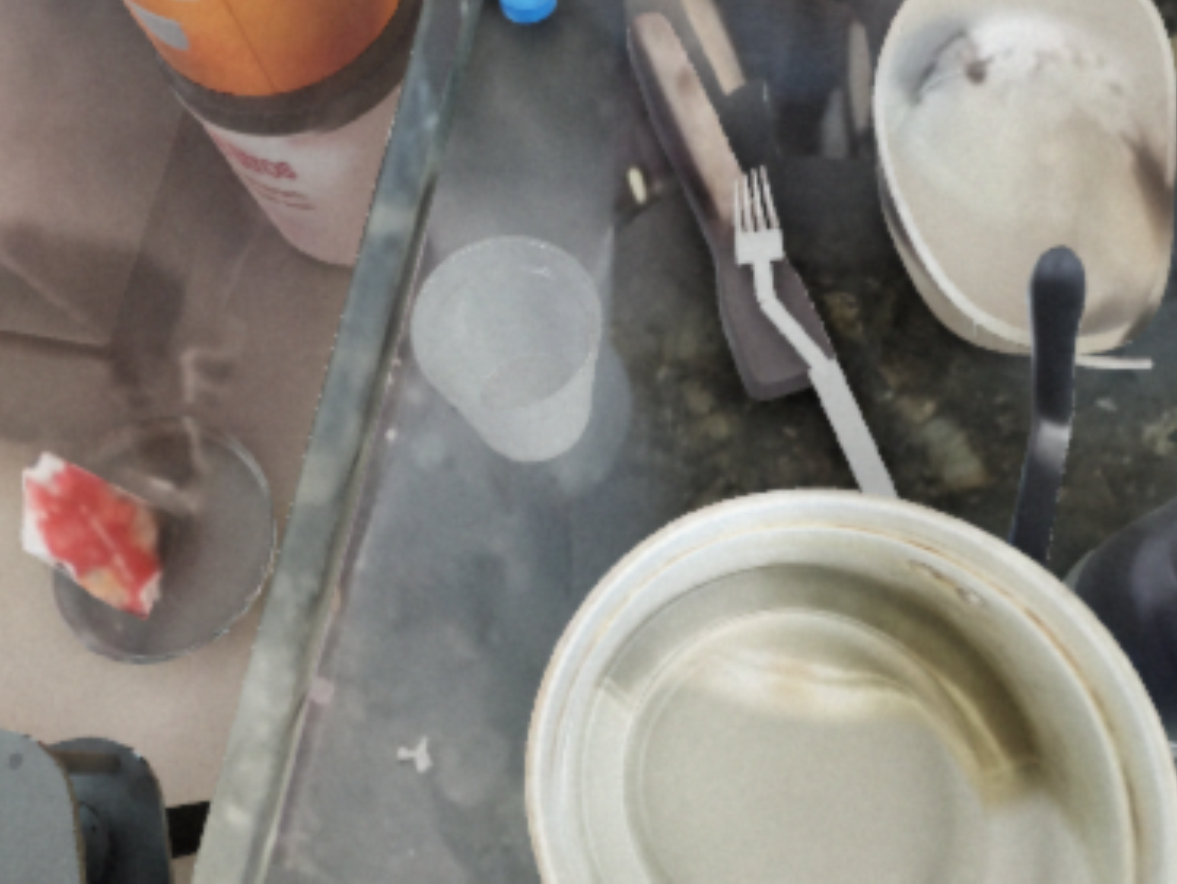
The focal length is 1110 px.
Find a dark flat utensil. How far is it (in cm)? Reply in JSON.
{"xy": [765, 379], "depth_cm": 46.1}
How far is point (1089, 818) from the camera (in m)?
0.343
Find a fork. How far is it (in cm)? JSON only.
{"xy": [863, 459], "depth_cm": 45.2}
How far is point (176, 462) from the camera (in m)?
1.379
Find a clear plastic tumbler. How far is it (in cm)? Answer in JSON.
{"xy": [526, 313], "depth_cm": 46.5}
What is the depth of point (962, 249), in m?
0.488
